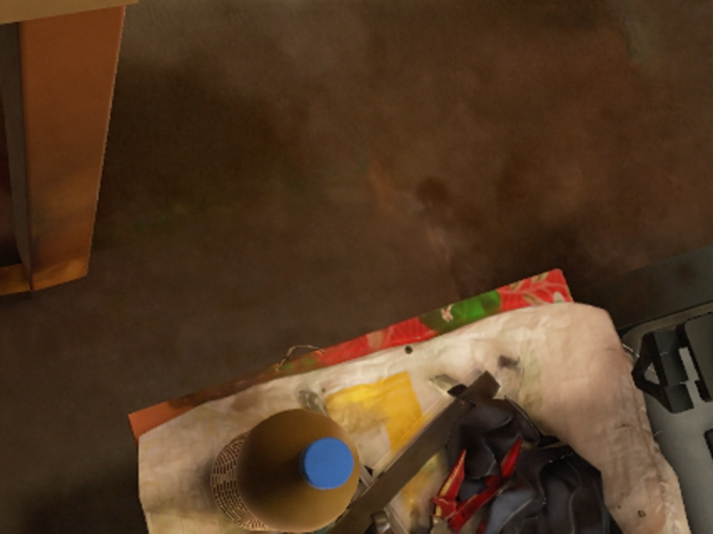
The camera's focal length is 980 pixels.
Measured from the camera, the pliers at x=444, y=516 are 88.2 cm away.
Along the camera's viewing axis, the spot at x=683, y=446 is 110.8 cm out.
The distance from the camera to the dark rag at x=491, y=428 comes out to 90.9 cm.
The depth at the long dark metal bar at x=439, y=423 is 91.5 cm.
